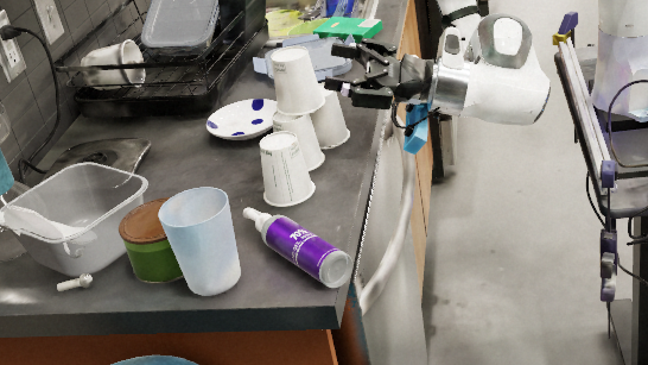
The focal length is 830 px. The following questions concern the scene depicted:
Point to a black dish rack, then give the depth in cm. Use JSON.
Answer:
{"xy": [175, 87], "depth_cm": 167.5}

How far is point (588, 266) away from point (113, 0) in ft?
4.772

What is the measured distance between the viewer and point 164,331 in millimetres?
1102

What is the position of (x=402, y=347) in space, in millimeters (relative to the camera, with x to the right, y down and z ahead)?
(145, 302, 1530)

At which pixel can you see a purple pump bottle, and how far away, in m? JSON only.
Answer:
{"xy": [326, 266], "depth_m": 1.034}

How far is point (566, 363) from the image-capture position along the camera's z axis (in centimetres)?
204.7

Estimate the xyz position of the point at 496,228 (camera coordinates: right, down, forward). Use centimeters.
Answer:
(53.3, 14.3, 256.4)

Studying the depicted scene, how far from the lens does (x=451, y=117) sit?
2684 millimetres

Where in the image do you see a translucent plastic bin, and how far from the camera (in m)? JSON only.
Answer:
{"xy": [65, 203], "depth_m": 1.276}

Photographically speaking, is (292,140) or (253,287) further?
(292,140)

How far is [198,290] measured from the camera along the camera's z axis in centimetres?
108.5

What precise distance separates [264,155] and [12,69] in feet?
1.716

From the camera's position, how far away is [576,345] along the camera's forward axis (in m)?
2.092

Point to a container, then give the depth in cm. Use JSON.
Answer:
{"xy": [185, 16], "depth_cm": 172.4}

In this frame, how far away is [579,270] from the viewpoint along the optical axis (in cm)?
233.2

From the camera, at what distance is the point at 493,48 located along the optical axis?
126.3 cm

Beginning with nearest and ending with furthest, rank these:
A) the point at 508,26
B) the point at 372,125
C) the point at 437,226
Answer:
1. the point at 508,26
2. the point at 372,125
3. the point at 437,226

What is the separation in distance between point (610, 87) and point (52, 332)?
983mm

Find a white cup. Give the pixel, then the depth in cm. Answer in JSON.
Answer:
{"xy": [287, 63], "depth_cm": 125.7}

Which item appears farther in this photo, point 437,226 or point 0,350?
point 437,226

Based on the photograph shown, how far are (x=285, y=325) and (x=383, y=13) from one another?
99.6cm

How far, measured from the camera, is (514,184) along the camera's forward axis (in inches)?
108.42
